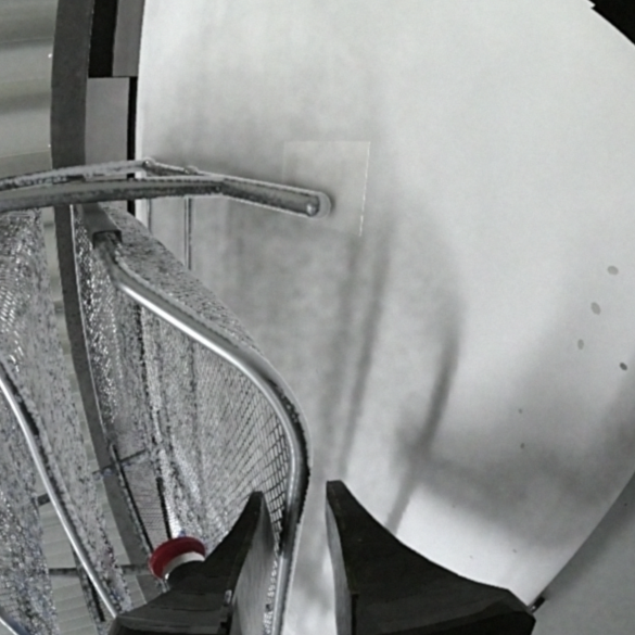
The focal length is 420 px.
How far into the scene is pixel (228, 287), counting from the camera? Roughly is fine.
23 centimetres
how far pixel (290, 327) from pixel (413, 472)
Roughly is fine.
8 centimetres
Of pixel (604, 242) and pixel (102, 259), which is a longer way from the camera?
pixel (102, 259)
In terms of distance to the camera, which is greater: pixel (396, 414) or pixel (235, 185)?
pixel (235, 185)
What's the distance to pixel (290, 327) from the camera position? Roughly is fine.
18 centimetres
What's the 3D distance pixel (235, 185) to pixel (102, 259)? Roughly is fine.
7 centimetres
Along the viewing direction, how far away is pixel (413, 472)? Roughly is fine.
13 centimetres
